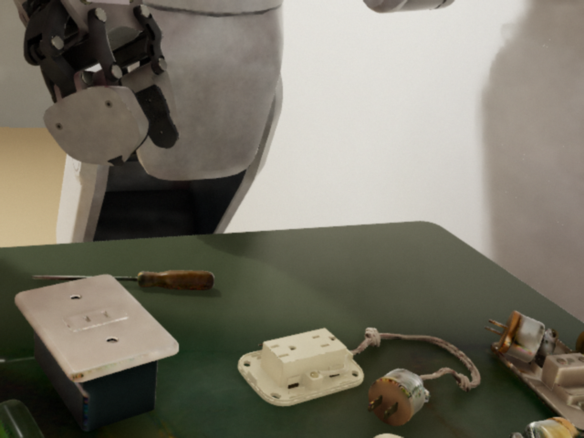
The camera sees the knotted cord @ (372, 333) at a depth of five hundred eighty millimetres.
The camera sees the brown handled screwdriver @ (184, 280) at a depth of six hundred twenty-four millimetres.
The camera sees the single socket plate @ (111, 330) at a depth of four hundred sixty millimetres.
